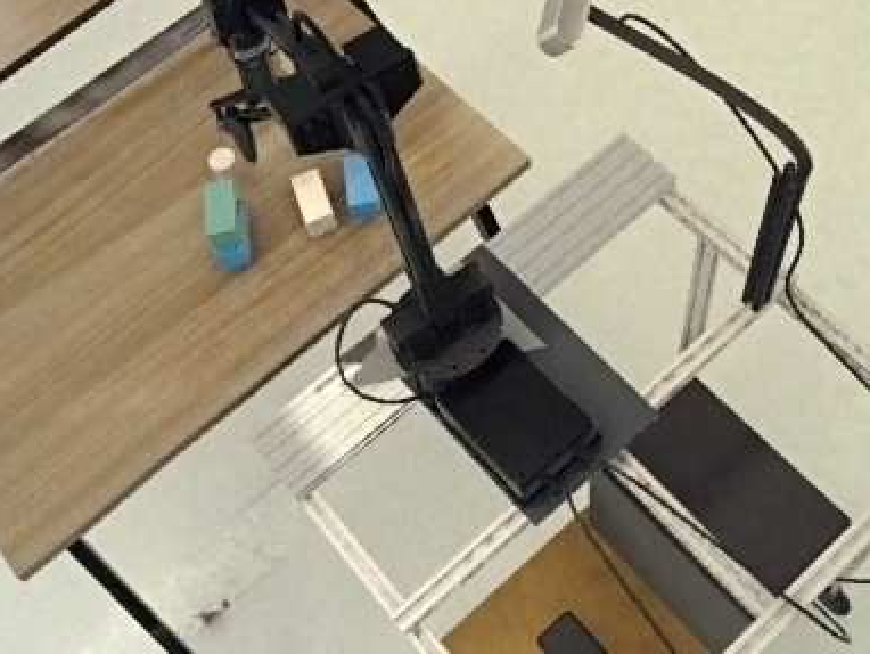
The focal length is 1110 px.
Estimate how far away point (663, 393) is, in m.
1.031
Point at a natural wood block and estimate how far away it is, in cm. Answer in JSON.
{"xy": [306, 194], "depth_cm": 114.1}
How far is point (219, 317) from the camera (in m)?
1.117
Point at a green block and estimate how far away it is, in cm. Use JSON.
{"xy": [219, 222], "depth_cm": 110.0}
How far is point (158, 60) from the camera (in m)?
1.285
